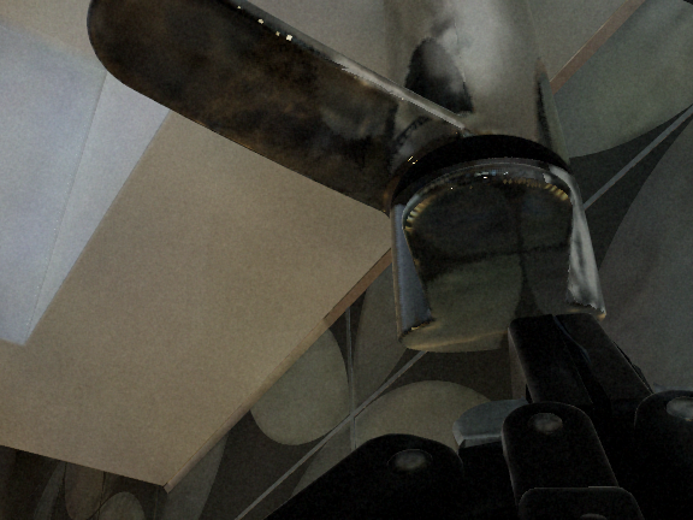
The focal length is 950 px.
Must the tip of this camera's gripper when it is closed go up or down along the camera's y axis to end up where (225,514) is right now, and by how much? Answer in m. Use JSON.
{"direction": "down", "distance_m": 0.115}

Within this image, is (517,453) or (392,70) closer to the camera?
(517,453)

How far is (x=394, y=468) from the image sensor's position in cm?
11.3

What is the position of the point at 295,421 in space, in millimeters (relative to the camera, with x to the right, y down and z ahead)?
(-25, 79, 469)

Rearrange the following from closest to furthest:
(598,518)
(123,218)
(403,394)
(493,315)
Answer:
(598,518), (493,315), (403,394), (123,218)

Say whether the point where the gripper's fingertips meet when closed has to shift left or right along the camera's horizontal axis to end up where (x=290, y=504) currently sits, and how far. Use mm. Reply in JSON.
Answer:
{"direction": "left", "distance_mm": 42}

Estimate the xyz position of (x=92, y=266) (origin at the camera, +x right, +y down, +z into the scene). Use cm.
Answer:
(-11.6, 0.3, 43.9)

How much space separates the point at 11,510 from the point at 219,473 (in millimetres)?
525

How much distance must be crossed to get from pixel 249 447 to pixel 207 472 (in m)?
0.052

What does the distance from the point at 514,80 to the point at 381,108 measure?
46 mm

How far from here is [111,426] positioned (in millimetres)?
538

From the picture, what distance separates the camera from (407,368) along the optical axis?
0.394m

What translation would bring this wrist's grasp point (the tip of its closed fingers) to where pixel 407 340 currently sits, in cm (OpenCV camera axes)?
(-2.0, 0.2, 7.3)

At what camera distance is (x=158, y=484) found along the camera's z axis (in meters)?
0.588

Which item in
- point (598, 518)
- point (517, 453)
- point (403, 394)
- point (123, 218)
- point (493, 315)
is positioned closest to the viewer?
point (598, 518)

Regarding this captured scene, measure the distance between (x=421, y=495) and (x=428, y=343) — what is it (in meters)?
0.139

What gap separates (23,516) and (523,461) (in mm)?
887

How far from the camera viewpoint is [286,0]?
0.339 m

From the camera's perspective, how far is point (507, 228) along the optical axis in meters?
0.170

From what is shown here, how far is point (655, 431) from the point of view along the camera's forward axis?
0.116 m

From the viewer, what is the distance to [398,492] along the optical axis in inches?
4.26

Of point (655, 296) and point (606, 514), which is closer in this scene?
point (606, 514)

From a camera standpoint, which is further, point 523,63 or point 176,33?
point 523,63

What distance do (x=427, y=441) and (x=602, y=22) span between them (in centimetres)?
26.9

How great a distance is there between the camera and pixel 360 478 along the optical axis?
0.112m

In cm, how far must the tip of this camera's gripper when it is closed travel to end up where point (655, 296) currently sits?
13.1

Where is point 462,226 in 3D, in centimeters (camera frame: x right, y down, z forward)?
(2.1, -0.6, 16.9)
